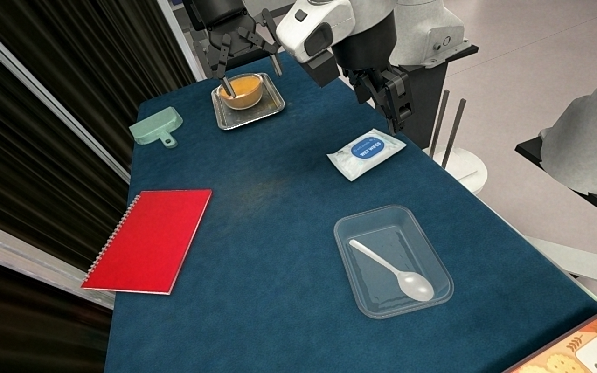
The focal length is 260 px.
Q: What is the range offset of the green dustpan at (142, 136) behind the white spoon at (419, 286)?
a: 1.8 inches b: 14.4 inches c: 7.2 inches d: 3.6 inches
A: b: 14.4 inches
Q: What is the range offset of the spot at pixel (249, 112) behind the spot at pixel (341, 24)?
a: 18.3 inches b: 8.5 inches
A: a: 18.3 inches
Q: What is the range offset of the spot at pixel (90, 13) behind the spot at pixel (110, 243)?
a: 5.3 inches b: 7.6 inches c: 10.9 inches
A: c: 10.9 inches
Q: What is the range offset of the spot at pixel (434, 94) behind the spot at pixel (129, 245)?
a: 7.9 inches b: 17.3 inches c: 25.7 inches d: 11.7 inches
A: d: 11.7 inches
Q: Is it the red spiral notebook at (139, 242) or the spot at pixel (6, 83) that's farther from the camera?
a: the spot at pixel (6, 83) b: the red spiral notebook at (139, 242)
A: a: the spot at pixel (6, 83)
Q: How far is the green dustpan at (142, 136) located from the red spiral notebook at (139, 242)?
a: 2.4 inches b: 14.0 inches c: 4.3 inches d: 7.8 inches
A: b: 14.0 inches
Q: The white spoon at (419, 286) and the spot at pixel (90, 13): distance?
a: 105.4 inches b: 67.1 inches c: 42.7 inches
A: c: 42.7 inches
